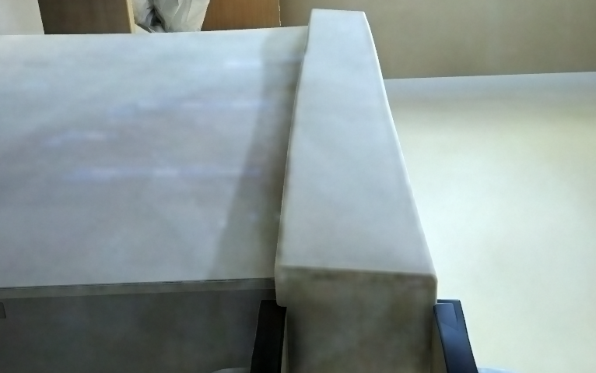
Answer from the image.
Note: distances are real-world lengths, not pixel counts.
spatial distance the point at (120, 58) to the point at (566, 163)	178.5 centimetres
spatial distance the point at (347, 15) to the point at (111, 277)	36.5 centimetres
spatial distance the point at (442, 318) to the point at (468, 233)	153.3 centimetres
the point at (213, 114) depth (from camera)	31.9 centimetres
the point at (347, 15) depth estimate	51.8 centimetres
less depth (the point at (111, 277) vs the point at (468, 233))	the point at (111, 277)
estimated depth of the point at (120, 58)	46.4 centimetres
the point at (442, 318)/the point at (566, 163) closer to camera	the point at (442, 318)
